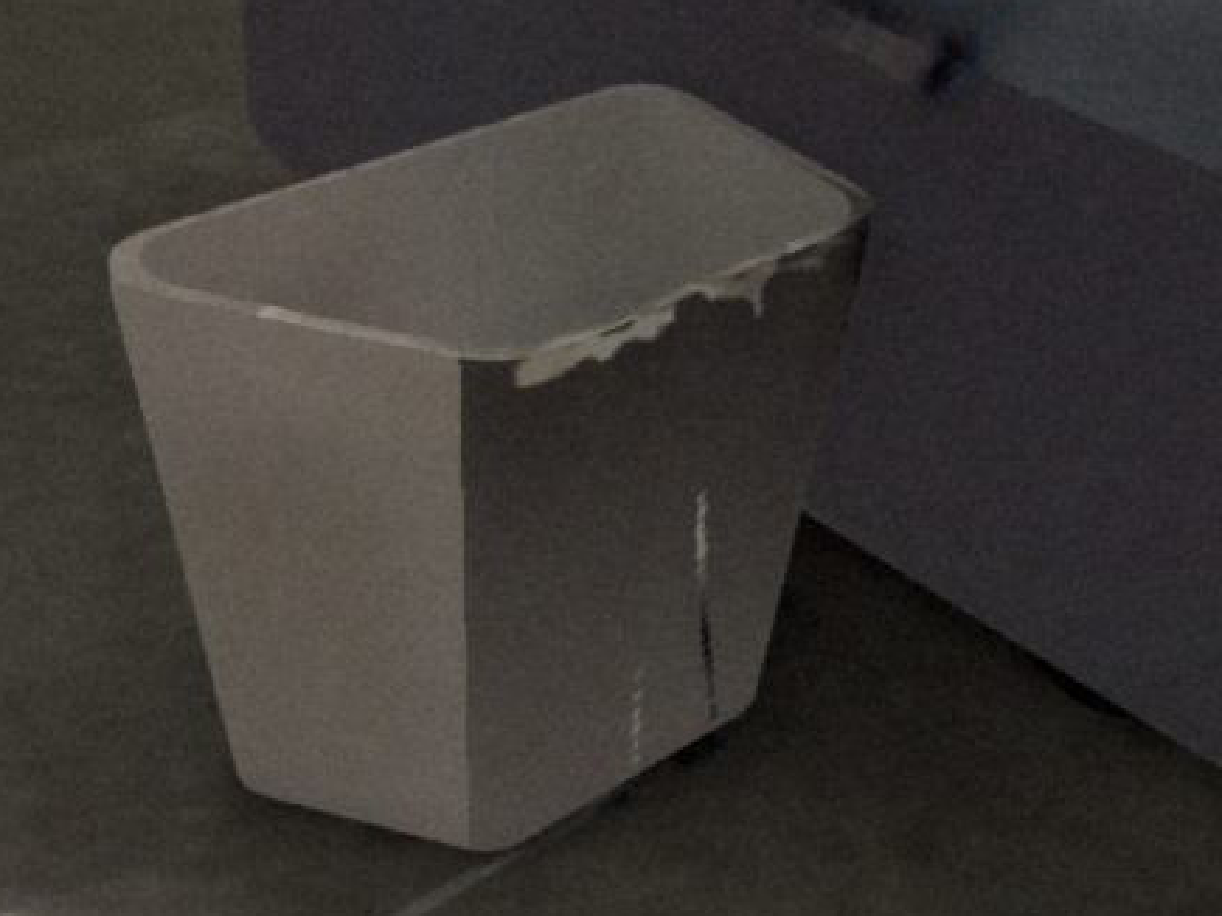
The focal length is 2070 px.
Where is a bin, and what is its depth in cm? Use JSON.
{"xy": [422, 583], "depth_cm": 75.7}
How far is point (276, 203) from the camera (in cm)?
77.4
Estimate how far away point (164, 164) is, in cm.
132.6
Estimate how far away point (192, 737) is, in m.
0.884
